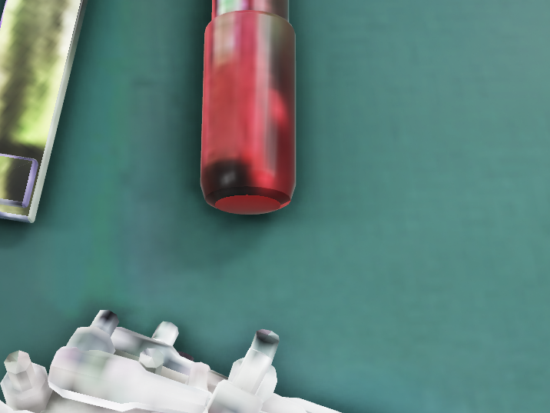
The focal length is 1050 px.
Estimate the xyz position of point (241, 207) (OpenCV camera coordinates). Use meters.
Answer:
(-0.007, 0.000, 0.210)

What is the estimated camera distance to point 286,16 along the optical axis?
21.8 cm

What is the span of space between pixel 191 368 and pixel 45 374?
0.025m

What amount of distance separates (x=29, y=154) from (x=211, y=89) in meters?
0.039

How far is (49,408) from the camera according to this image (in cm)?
18.6

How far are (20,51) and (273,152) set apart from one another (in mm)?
59

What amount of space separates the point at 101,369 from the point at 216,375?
22 mm

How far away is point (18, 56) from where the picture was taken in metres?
0.221

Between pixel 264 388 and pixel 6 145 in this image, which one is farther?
pixel 6 145

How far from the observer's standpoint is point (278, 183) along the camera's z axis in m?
0.204

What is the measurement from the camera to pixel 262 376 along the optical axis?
176 millimetres

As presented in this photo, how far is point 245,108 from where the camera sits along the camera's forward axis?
0.205 metres

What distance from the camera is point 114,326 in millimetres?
194

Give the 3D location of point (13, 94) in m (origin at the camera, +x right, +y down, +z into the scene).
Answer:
(-0.053, -0.023, 0.218)

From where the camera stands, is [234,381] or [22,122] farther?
[22,122]

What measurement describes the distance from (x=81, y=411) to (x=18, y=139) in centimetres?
6.0

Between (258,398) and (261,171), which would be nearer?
(258,398)

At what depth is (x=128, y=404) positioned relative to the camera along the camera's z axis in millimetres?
180

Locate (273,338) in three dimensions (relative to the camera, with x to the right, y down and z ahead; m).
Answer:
(0.000, 0.023, 0.182)

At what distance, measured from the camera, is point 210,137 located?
0.679 ft
